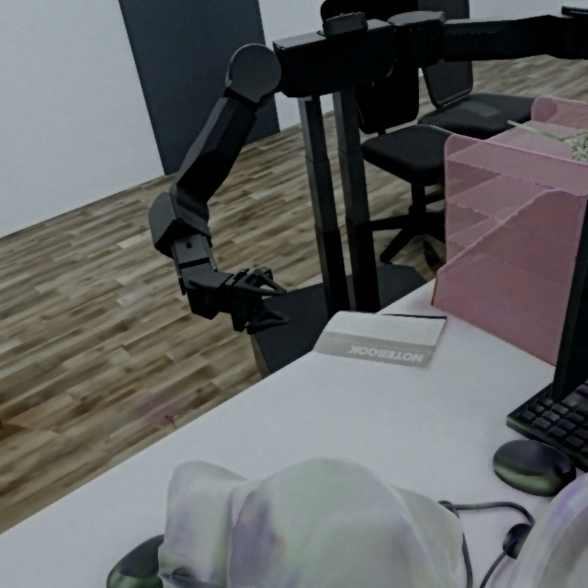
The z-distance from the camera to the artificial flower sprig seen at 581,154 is 95.1 cm.
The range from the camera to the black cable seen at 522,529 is 75.9 cm.
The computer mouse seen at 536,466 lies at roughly 81.7 cm from the camera.
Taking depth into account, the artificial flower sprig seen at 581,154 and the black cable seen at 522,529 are 52.2 cm apart.
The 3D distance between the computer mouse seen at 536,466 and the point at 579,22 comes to 103.9 cm.
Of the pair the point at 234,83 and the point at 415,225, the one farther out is the point at 415,225.
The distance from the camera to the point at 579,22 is 142.6 cm.
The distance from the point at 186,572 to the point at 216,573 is 2.6 cm.
